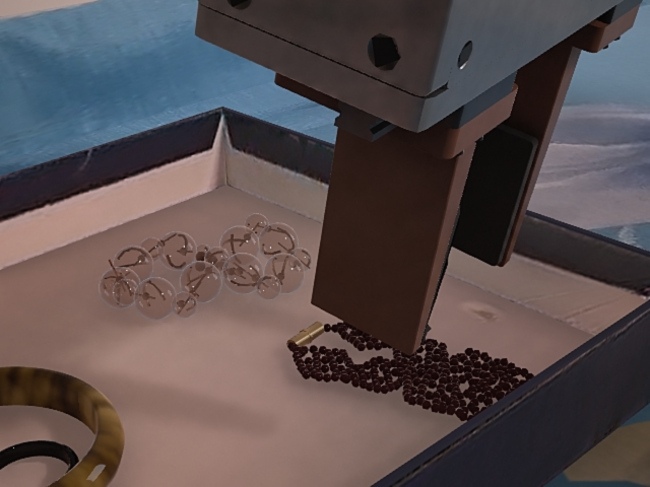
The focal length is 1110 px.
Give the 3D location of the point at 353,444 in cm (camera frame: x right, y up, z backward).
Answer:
(0.7, -4.8, -26.5)

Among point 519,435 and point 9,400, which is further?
point 9,400

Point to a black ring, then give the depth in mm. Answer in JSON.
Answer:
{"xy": [40, 448], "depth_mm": 259}

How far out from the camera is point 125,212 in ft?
1.25

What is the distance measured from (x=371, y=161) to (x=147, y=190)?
0.578ft

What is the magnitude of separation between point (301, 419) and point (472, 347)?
5.7cm

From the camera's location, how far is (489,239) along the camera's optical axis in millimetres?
274

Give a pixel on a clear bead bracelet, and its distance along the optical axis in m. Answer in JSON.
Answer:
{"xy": [277, 271], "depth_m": 0.324}

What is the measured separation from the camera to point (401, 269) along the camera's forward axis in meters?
0.23

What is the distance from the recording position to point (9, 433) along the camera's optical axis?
0.890ft

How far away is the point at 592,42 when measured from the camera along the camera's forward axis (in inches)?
9.57

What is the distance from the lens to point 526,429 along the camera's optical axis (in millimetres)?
237

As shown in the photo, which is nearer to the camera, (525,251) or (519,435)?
(519,435)

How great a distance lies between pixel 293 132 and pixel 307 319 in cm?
8.1

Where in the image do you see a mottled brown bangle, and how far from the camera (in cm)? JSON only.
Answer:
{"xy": [11, 377], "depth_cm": 27.5}

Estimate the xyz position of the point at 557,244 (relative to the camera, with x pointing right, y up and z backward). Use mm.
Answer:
(65, 0, -308)

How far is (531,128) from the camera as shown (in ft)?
0.85

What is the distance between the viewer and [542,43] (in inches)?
7.76

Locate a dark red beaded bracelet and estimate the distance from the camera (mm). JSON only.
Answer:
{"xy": [429, 370], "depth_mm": 286}

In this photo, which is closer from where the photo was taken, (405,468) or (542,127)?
(405,468)

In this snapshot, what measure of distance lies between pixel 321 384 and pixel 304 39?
138 mm
